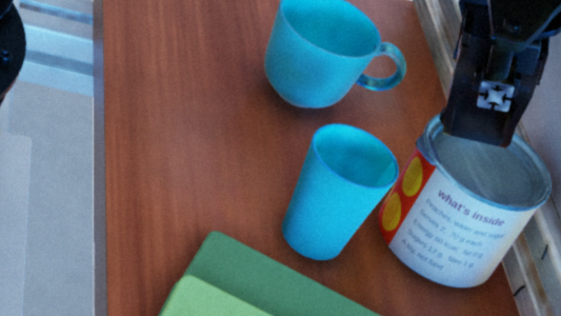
Input: Pixel column 27, row 147 is it farther from camera than the can located at column 454, row 249?
Output: No.
Input: How far is the teal cup located at column 343, row 191 from me, looking through this camera? I need it in cm.
Output: Approx. 52.8 cm.
Input: Which is farther from the spot the photo was taken from, pixel column 324, row 19 or pixel column 465, row 177?
Output: Pixel column 324, row 19.
Input: Tell me how far into the scene the turquoise mug located at column 323, row 70 sits, measured from the camera. I need it in cm.
Output: Approx. 61.4 cm.
Input: Of pixel column 207, row 208 and pixel column 325, row 120, which has the smaller depth?
Output: Pixel column 207, row 208.
